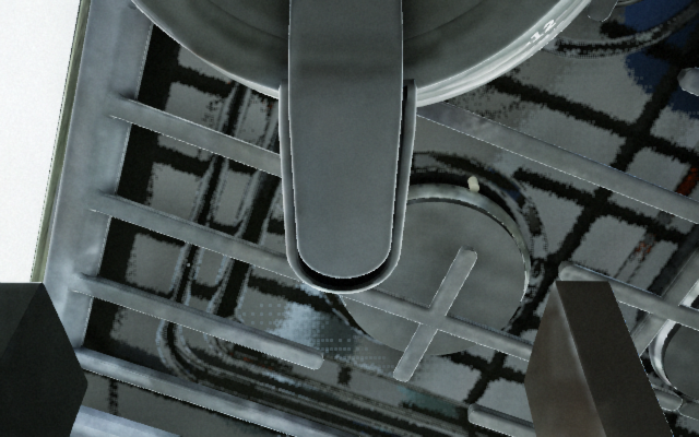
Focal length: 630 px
What's the distance to the spot at (534, 436) from the camera position? Measure in m. approximately 0.352m
What's the distance to the spot at (1, 229) from the camera position? Measure in m. approximately 0.354m
What's the distance to the spot at (10, 21) from the camera position? Measure in m. approximately 0.299m
What's the distance to the spot at (175, 123) from the camera position? Measure in m. approximately 0.281m
What's the distance to the spot at (127, 203) from the camera position? Measure in m. approximately 0.303m
What's the distance to the spot at (30, 134) from the camera position? Measure in m. approximately 0.326m
Is the spot at (500, 2) in excess of 0.05m from the lens? True or false? true
Can you measure the spot at (534, 436) to the spot at (500, 2)? Measure in m. approximately 0.296m
